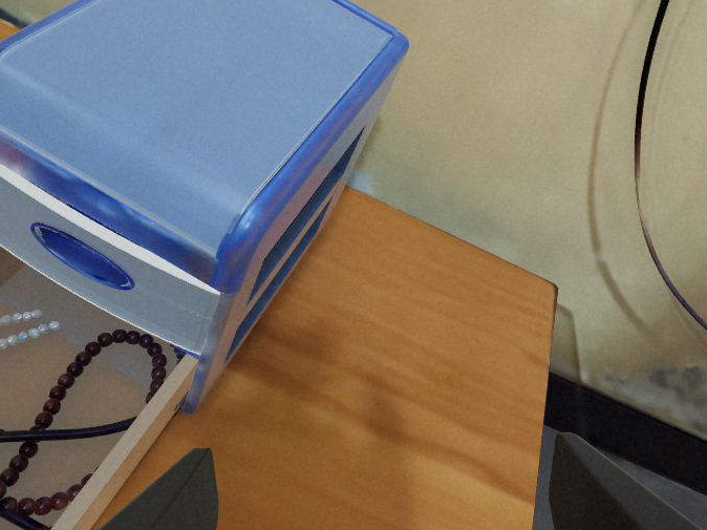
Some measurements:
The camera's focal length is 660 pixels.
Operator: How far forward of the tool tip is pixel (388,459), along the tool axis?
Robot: 8.3 inches
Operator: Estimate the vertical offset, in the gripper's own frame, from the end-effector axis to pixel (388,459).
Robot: Down by 7.7 inches
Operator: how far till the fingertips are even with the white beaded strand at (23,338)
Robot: 8.1 inches
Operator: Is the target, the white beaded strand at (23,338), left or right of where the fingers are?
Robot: Left
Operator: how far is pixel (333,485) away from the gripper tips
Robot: 10.7 inches
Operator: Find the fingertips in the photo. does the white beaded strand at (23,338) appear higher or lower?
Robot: Higher
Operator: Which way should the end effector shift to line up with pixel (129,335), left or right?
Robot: Left
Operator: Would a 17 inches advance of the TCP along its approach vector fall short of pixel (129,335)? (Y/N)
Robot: N
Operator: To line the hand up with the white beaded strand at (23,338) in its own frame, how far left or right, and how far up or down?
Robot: Left by 7.2 inches, down by 4.2 inches
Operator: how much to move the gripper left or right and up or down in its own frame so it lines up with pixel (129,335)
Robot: Left by 5.3 inches, down by 4.5 inches
